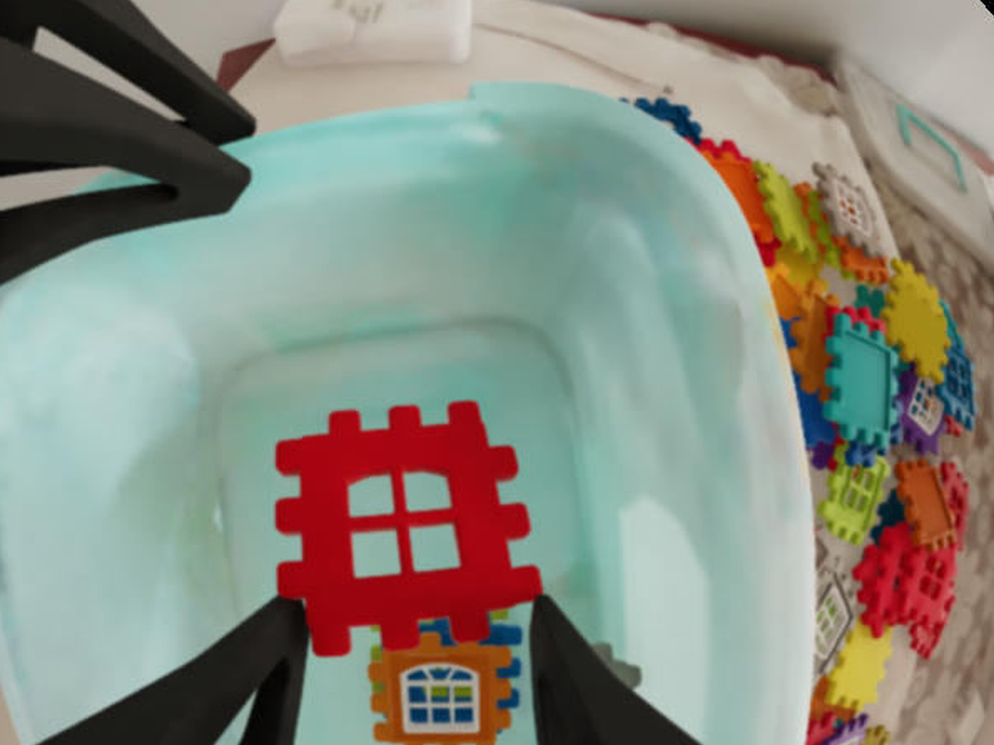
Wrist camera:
**Question:** Report the distance the white power strip at (328, 12) lies ahead of the fingertips along the gripper's heading.
**Answer:** 172 mm.

**Question:** From the tips of the fingers, how far forward along the approach axis is the orange waffle block at (862, 268)?
**Answer:** 133 mm.

**Question:** How far from the tips of my gripper is the grey waffle block at (831, 582)?
**Answer:** 212 mm.

**Question:** Am I to the right of the orange waffle block at (862, 268), meaning I should slide left? Answer yes or no.
**Answer:** No.

